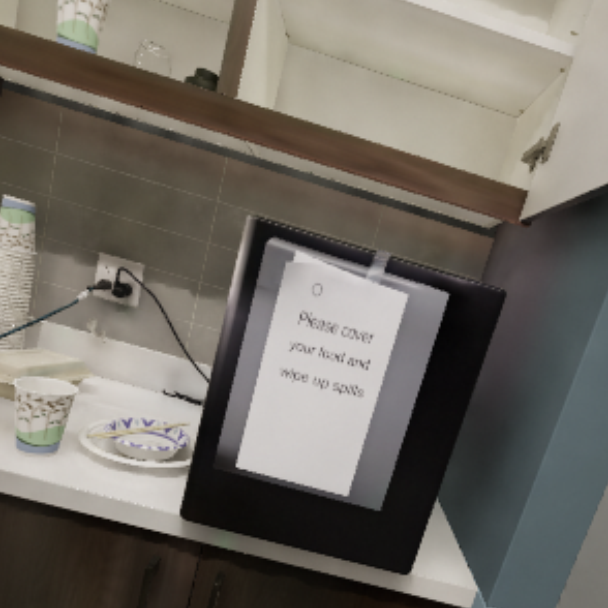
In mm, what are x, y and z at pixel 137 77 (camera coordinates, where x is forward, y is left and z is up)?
(1010, 283, 377)

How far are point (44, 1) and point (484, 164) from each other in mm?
1081

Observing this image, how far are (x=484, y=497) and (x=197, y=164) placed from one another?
1.028m

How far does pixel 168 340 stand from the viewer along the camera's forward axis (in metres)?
1.341

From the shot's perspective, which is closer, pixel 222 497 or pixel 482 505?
pixel 222 497

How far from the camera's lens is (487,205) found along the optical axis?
3.124 feet

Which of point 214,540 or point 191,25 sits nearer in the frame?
point 214,540

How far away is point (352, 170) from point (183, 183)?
527mm

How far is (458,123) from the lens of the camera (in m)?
1.260

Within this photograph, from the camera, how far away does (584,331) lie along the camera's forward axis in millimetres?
637

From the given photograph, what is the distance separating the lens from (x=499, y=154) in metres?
1.251

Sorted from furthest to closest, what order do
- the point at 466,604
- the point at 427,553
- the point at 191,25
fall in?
the point at 191,25 > the point at 427,553 > the point at 466,604

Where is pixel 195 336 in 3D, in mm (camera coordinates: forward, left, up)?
(1335, 275, -108)

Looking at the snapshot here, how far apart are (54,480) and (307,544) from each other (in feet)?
1.287

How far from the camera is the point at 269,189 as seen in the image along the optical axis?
1314mm

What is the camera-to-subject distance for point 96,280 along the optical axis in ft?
4.430

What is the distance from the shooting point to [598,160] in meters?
0.674

